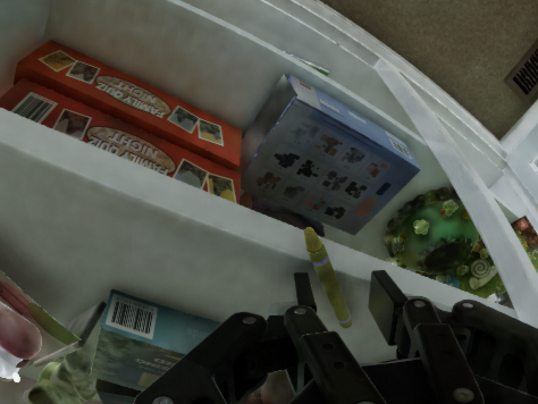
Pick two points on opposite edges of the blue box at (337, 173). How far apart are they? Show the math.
Real size ≈ 20.5 cm
Edges: (251, 122), (387, 203)
Size in the image = √((387 − 251)² + (203 − 122)²) = 158 px
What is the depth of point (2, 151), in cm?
11.4
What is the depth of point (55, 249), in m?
0.156
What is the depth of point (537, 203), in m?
0.716
